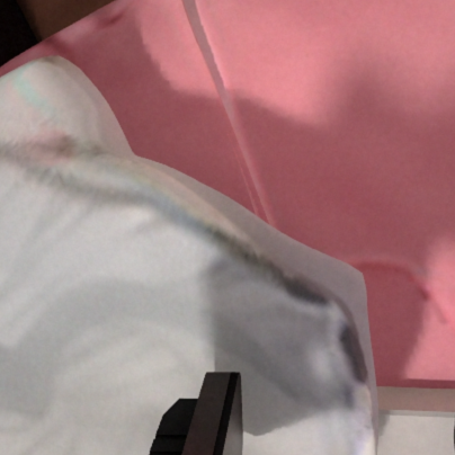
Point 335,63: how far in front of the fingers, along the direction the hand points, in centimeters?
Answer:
around 5.6 centimeters
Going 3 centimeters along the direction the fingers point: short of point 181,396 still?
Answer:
no
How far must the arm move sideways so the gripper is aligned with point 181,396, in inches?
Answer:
left: 1.5 inches
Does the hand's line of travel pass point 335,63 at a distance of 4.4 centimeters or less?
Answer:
no
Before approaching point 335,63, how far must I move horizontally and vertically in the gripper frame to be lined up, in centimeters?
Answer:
left: 0.1 centimeters, then up: 6.8 centimeters
